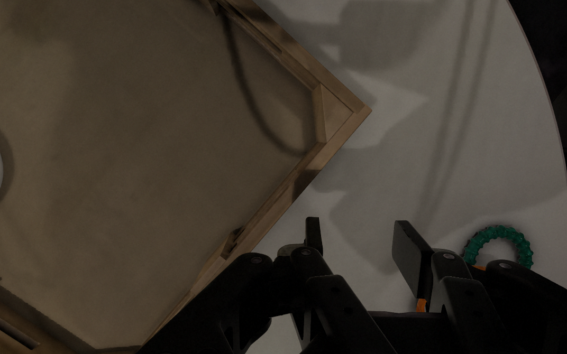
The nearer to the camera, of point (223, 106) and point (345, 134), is point (345, 134).
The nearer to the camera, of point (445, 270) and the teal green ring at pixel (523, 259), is point (445, 270).
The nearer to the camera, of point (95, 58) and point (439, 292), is point (439, 292).
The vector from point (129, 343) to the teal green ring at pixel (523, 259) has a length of 13.5 in.
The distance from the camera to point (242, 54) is 9.5 in.
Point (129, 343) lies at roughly 10.7 in from the camera.
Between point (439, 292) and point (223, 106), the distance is 7.8 in.
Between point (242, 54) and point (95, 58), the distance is 4.2 in.
